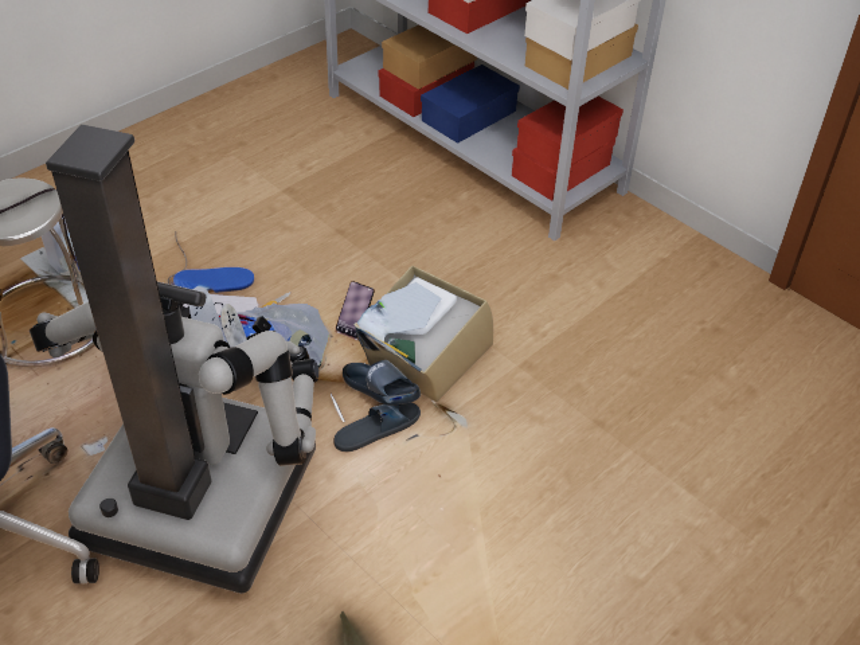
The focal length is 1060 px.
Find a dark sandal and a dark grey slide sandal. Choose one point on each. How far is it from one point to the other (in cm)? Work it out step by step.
Dark sandal: pixel (372, 423), depth ≈ 300.8 cm
Dark grey slide sandal: pixel (401, 390), depth ≈ 300.4 cm
Gap in the image plane ≈ 12.5 cm
Depth gap = 300.8 − 300.4 = 0.4 cm
Straight-line distance = √(gap in the image plane² + depth gap²) = √(12.5² + 0.4²) = 12.5 cm
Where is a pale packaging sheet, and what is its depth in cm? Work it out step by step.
Pixel: (418, 307)
Edge pixels: (388, 294), (428, 330)
Size in pixels = √((428 − 388)² + (330 − 294)²) = 54 px
Physical size ≈ 16.5 cm
Distance = focal length × physical size ÷ size in pixels = 1060 × 16.5 ÷ 54 = 323.9 cm
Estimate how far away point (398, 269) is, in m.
3.502
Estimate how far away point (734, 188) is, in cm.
348.1
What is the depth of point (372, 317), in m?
3.054
